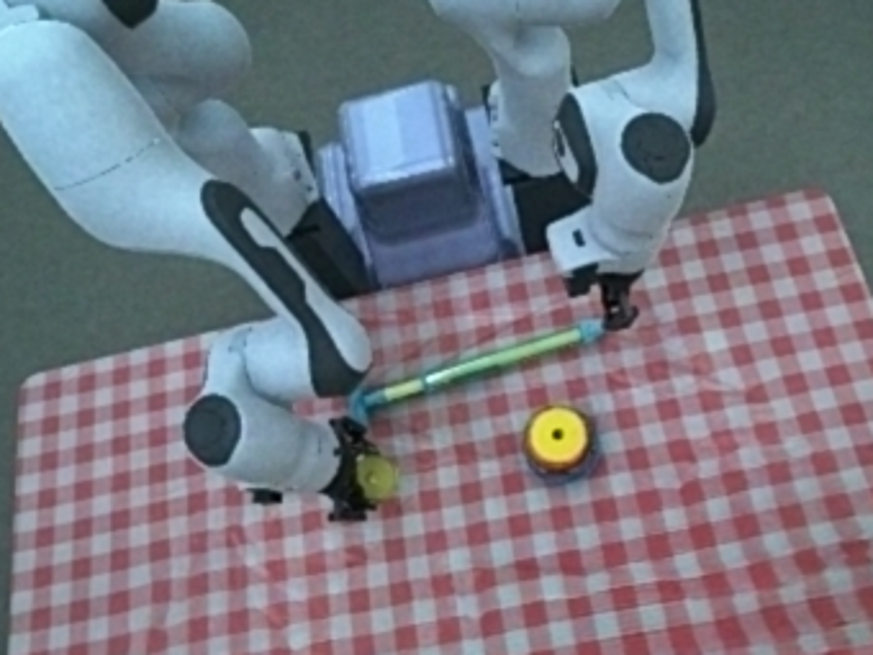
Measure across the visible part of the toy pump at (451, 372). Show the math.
Actual size ≈ 39.3 cm
Opposite edges: (352, 410), (587, 321)
Size in the image = √((587 − 352)² + (410 − 321)²) = 251 px
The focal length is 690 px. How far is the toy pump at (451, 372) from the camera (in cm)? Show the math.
Depth = focal length × actual size ÷ size in the image = 690 × 39.3 ÷ 251 = 108.0 cm
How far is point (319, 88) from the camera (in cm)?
222.6
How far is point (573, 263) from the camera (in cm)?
76.9
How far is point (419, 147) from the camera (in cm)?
120.7
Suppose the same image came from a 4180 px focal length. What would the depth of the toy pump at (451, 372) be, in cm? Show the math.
Depth = focal length × actual size ÷ size in the image = 4180 × 39.3 ÷ 251 = 654.5 cm
